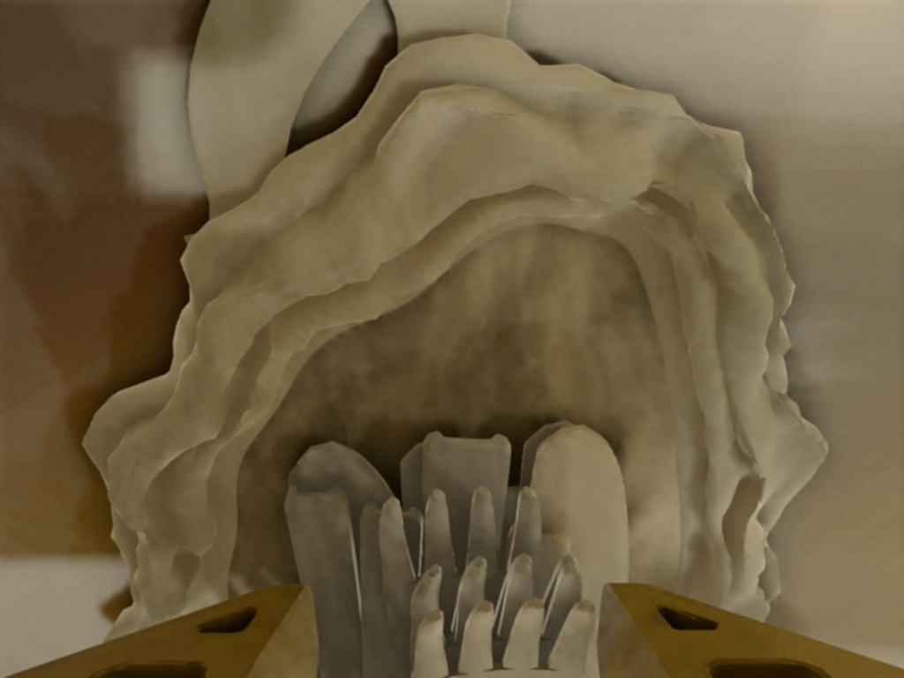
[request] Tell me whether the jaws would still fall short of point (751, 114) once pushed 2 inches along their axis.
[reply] No.
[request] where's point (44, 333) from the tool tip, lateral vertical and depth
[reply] Left by 2.4 inches, then up by 1.2 inches, then forward by 0.9 inches.
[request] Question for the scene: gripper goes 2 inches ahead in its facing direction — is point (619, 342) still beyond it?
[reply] No.
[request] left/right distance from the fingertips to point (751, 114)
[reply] Right by 1.4 inches.
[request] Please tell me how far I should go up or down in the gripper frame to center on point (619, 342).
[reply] Up by 1.2 inches.
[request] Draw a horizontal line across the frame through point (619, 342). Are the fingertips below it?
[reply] Yes.
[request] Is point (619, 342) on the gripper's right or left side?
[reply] Right.
